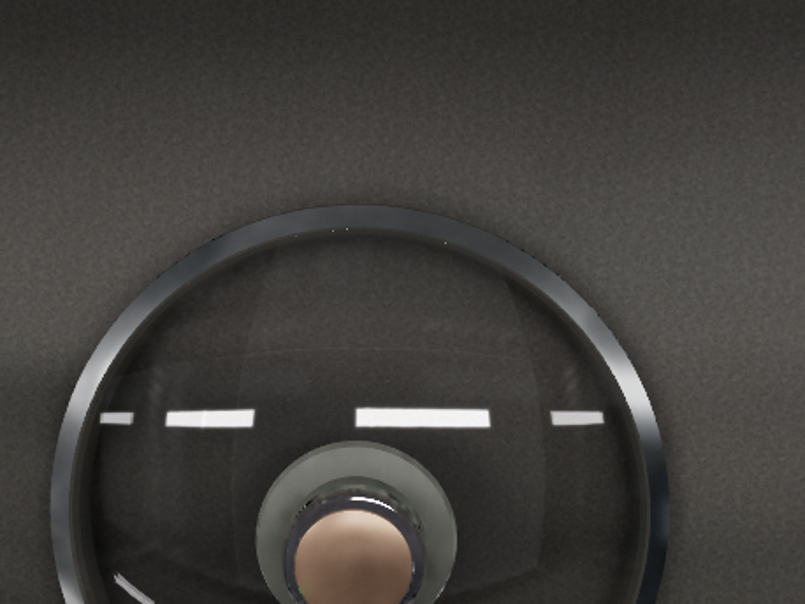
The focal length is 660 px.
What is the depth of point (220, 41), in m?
0.261
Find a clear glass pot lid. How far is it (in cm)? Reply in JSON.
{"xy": [475, 418], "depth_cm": 24.1}
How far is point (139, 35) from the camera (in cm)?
26.1
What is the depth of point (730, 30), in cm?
25.9
